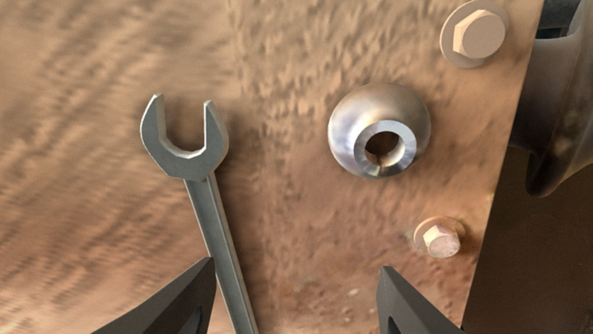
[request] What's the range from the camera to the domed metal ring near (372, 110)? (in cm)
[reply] Depth: 12.1 centimetres.
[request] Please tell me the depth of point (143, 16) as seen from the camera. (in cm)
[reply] Roughly 12.8 centimetres from the viewpoint.
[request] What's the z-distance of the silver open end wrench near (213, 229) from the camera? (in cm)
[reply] It's about 16.5 centimetres away.
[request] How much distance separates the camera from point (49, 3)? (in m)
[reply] Around 0.129 metres.
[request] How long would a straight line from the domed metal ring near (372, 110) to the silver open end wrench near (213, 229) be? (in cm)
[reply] Just about 10.1 centimetres.
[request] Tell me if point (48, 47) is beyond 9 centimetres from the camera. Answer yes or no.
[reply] Yes
